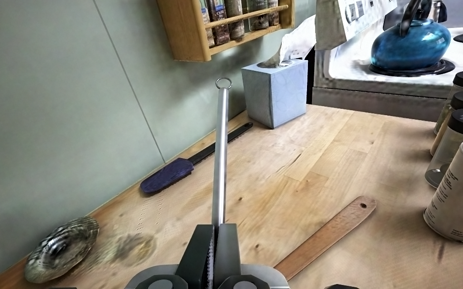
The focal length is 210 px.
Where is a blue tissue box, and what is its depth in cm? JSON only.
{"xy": [271, 106], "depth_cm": 47.3}
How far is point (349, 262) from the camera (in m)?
0.235
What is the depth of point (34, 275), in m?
0.266
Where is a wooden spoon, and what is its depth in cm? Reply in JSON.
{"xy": [368, 205], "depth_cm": 28.1}
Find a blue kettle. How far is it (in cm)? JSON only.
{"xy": [408, 45], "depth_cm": 59.5}
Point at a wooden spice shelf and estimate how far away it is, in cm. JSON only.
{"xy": [196, 47], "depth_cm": 35.6}
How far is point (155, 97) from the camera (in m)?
0.411
